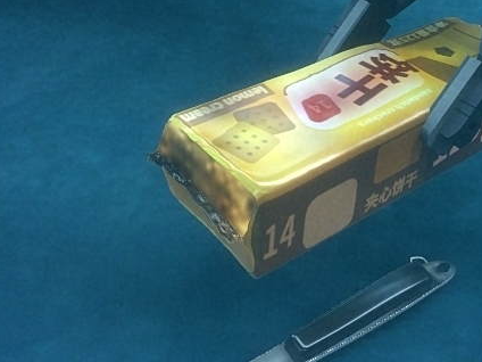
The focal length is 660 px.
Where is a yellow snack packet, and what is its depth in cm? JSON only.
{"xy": [269, 178], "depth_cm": 21.1}
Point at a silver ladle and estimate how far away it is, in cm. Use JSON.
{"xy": [302, 340], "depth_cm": 24.2}
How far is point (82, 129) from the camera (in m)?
0.36
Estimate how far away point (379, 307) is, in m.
0.26
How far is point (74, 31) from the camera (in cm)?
45.4
